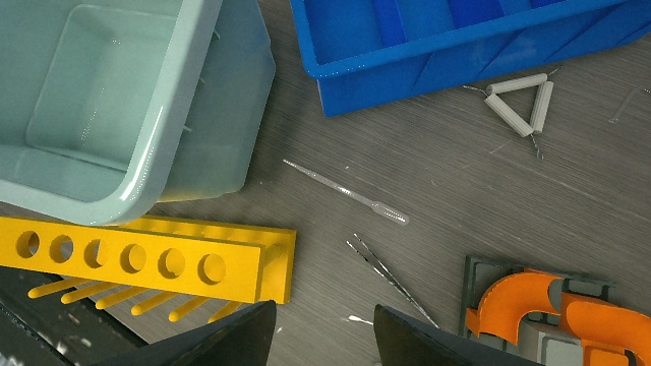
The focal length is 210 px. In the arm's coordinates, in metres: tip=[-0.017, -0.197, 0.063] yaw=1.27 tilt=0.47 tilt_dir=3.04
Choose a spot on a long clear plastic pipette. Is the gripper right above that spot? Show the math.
Long clear plastic pipette: at (395, 217)
Spot straight below the gripper: (338, 239)
Error right in the image ≈ 0.059 m
Error up in the image ≈ 0.025 m
Image right, in the arm's axes = (cos(yaw), sin(yaw)) = (cos(1.27), sin(1.27)) = (0.296, 0.955)
Image up, in the arm's axes = (-sin(yaw), cos(yaw)) = (-0.955, 0.296)
Move = error right × image right + error up × image up = 0.059 × (0.296, 0.955) + 0.025 × (-0.955, 0.296) = (-0.006, 0.064) m
Goal = tip + move = (-0.017, -0.197) + (-0.006, 0.064) = (-0.023, -0.133) m
Distance to move = √((-0.006)² + 0.064²) = 0.064 m
Lined up (within 0.02 m)? 0.064 ≥ 0.02, so no
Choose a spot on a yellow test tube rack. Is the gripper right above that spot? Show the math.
Yellow test tube rack: at (180, 268)
Spot straight below the gripper: (338, 239)
Error right in the image ≈ -0.176 m
Error up in the image ≈ -0.033 m
Image right, in the arm's axes = (cos(yaw), sin(yaw)) = (cos(1.27), sin(1.27)) = (0.296, 0.955)
Image up, in the arm's axes = (-sin(yaw), cos(yaw)) = (-0.955, 0.296)
Move = error right × image right + error up × image up = -0.176 × (0.296, 0.955) + (-0.033) × (-0.955, 0.296) = (-0.021, -0.178) m
Goal = tip + move = (-0.017, -0.197) + (-0.021, -0.178) = (-0.038, -0.375) m
Distance to move = √((-0.021)² + (-0.178)²) = 0.179 m
Lined up (within 0.02 m)? 0.179 ≥ 0.02, so no
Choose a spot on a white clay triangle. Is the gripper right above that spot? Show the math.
White clay triangle: at (540, 105)
Spot straight below the gripper: (338, 239)
Error right in the image ≈ 0.211 m
Error up in the image ≈ 0.140 m
Image right, in the arm's axes = (cos(yaw), sin(yaw)) = (cos(1.27), sin(1.27)) = (0.296, 0.955)
Image up, in the arm's axes = (-sin(yaw), cos(yaw)) = (-0.955, 0.296)
Move = error right × image right + error up × image up = 0.211 × (0.296, 0.955) + 0.140 × (-0.955, 0.296) = (-0.071, 0.243) m
Goal = tip + move = (-0.017, -0.197) + (-0.071, 0.243) = (-0.088, 0.046) m
Distance to move = √((-0.071)² + 0.243²) = 0.253 m
Lined up (within 0.02 m)? 0.253 ≥ 0.02, so no
